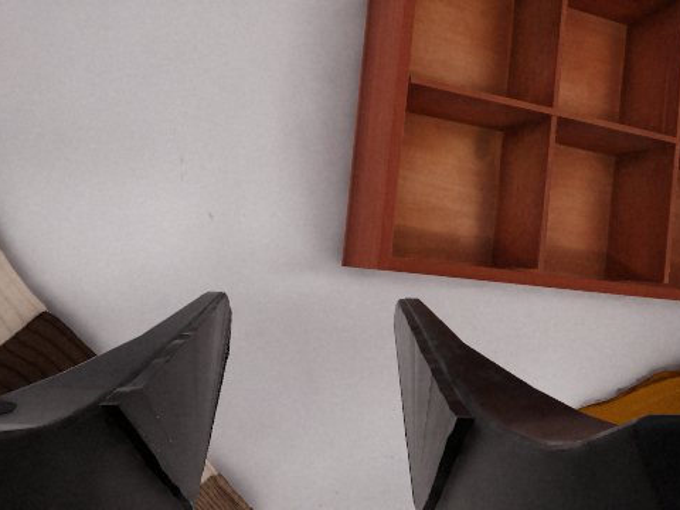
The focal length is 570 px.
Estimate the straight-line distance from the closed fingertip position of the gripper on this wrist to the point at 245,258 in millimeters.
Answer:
154

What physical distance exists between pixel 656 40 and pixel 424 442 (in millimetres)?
322

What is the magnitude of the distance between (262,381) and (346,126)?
0.469ft

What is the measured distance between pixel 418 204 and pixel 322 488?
16.2 cm

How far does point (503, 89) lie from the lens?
32.4 cm

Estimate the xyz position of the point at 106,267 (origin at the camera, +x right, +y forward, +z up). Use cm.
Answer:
(-11.0, 27.2, -0.6)

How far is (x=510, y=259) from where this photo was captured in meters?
0.304

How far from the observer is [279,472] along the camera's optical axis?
29.8 centimetres

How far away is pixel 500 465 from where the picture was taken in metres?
0.065

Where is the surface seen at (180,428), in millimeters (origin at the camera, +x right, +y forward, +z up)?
(-31, 110, -33)

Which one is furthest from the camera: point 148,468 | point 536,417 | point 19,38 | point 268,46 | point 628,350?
point 628,350

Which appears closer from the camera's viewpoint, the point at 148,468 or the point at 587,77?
the point at 148,468

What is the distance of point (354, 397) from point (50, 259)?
167 millimetres

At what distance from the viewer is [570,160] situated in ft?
1.110

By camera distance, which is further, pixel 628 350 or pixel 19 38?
pixel 628 350

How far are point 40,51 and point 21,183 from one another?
0.061 metres

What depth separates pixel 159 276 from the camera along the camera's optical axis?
27.9 cm

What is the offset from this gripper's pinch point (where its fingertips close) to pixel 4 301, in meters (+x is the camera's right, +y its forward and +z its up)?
(-0.138, 0.105, -0.011)

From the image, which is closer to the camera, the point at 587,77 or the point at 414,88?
the point at 414,88

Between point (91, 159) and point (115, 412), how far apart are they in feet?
0.711

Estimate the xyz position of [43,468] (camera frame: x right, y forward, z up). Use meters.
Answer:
(-0.034, 0.066, -0.024)

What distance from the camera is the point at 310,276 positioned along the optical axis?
0.302 metres

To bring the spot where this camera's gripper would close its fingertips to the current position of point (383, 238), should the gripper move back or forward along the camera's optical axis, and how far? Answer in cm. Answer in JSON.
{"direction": "forward", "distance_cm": 11.0}

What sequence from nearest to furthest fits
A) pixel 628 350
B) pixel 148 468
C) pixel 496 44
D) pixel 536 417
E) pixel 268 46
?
pixel 536 417, pixel 148 468, pixel 268 46, pixel 496 44, pixel 628 350

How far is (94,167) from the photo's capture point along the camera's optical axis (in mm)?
270

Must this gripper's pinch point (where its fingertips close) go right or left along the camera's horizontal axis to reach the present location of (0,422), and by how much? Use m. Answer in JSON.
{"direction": "left", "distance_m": 0.033}

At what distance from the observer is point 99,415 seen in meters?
0.079
